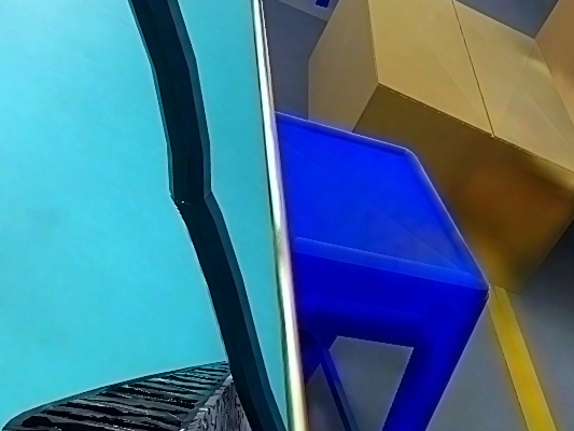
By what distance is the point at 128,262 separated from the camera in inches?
15.57

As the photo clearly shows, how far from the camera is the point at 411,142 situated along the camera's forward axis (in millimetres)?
1857

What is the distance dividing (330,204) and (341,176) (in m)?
0.067

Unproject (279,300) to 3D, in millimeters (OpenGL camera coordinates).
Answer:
(-3, -34, -415)

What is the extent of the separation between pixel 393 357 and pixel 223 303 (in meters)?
1.557

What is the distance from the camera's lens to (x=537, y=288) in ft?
6.880

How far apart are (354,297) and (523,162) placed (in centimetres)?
100.7

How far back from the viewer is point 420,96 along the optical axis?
183.4 centimetres

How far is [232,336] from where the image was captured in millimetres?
152

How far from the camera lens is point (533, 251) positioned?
6.491ft

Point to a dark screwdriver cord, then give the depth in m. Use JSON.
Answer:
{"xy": [168, 71], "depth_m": 0.124}

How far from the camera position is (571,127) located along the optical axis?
2073 millimetres

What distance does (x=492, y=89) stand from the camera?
2037mm

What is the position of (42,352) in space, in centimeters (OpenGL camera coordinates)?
(-7.8, -4.5, -33.8)
